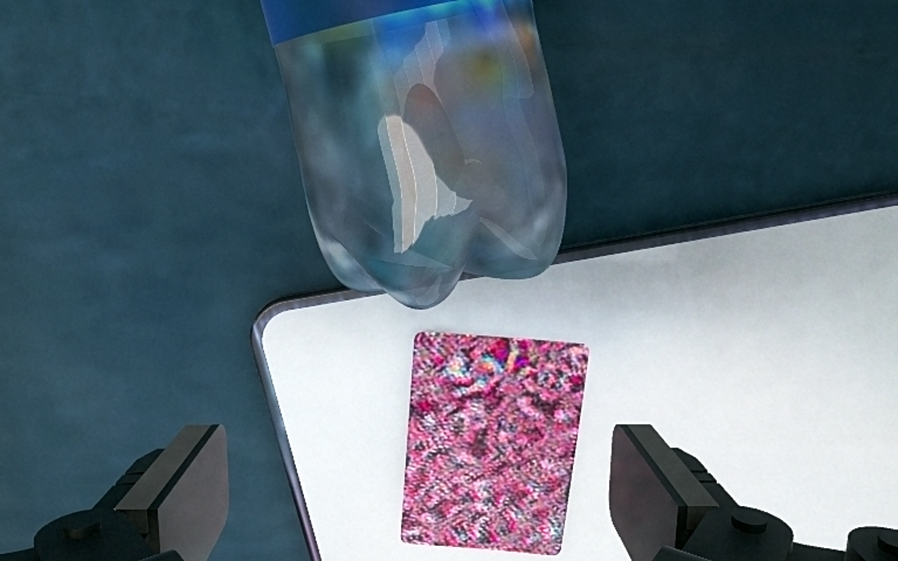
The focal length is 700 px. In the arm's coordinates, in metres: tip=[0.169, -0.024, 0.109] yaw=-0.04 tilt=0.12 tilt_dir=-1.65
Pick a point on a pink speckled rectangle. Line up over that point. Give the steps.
Pink speckled rectangle: pixel (464, 407)
Going straight down, the gripper lands at: (422, 331)
Error right in the picture ≈ 0.014 m
Error up in the picture ≈ -0.026 m
Picture right, in the arm's axes = (cos(yaw), sin(yaw)) = (cos(-0.04), sin(-0.04)) = (0.999, -0.040)
Picture up, in the arm's axes = (-sin(yaw), cos(yaw)) = (0.040, 0.999)
Move = error right × picture right + error up × picture up = 0.014 × (0.999, -0.040) + (-0.026) × (0.040, 0.999) = (0.013, -0.027) m
New position = tip + move = (0.169, -0.024) + (0.013, -0.027) = (0.182, -0.051) m
Length of the move = √(0.013² + (-0.027)²) = 0.030 m
Lined up to begin with (within 0.02 m)? 0.030 ≥ 0.02, so no
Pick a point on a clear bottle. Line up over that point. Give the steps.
Clear bottle: pixel (394, 103)
Going straight down, the gripper lands at: (422, 331)
Error right in the picture ≈ -0.006 m
Error up in the picture ≈ 0.073 m
Picture right, in the arm's axes = (cos(yaw), sin(yaw)) = (cos(-0.04), sin(-0.04)) = (0.999, -0.040)
Picture up, in the arm's axes = (-sin(yaw), cos(yaw)) = (0.040, 0.999)
Move = error right × picture right + error up × picture up = -0.006 × (0.999, -0.040) + 0.073 × (0.040, 0.999) = (-0.003, 0.073) m
New position = tip + move = (0.169, -0.024) + (-0.003, 0.073) = (0.166, 0.049) m
Length of the move = √((-0.003)² + 0.073²) = 0.073 m
Lined up to begin with (within 0.02 m)? 0.073 ≥ 0.02, so no
